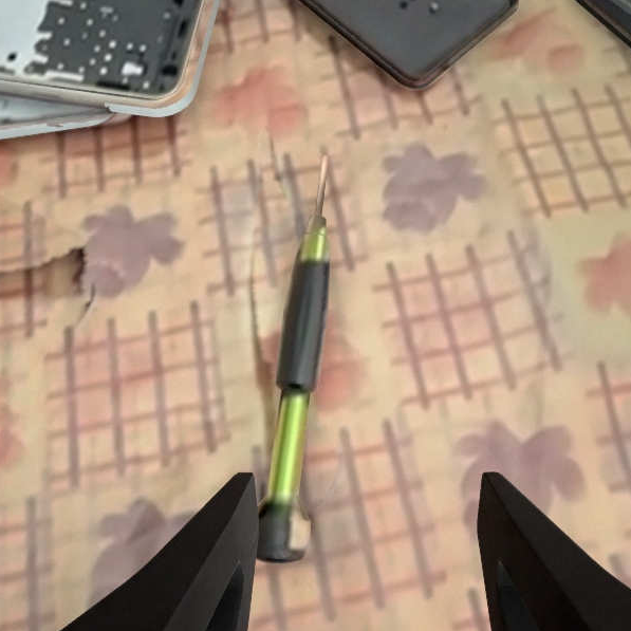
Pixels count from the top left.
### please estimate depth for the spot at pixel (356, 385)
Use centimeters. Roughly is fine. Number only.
19

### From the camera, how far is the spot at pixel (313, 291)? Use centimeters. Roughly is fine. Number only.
18

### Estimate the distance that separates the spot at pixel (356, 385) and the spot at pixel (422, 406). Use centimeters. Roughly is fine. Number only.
2

